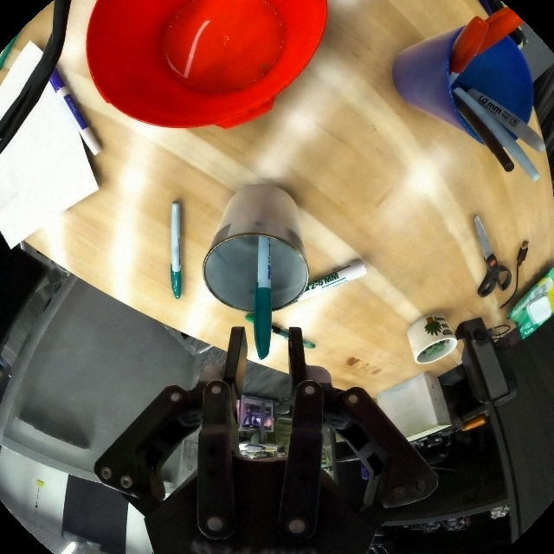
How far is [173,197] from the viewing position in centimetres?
22.5

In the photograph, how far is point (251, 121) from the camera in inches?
7.01

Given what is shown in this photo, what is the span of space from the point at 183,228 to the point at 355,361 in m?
0.396

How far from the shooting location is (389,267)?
28.8 centimetres

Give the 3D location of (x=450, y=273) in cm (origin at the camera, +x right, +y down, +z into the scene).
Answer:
(25.2, -0.4, 29.4)

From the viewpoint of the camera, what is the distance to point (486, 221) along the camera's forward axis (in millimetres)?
232

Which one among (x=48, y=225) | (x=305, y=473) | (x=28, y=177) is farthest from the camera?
(x=48, y=225)

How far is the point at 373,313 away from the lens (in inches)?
13.76

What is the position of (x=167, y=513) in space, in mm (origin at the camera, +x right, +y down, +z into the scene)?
(-38, 82, 50)

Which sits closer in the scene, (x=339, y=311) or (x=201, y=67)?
(x=201, y=67)

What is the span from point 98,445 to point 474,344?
1.428m

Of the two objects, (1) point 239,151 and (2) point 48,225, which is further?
(2) point 48,225

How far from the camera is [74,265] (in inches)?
11.12

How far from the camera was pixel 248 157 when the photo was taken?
20.0 centimetres

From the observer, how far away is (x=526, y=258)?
10.58 inches

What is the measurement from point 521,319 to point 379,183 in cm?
52.4

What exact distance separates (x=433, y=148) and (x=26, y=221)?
0.528 metres
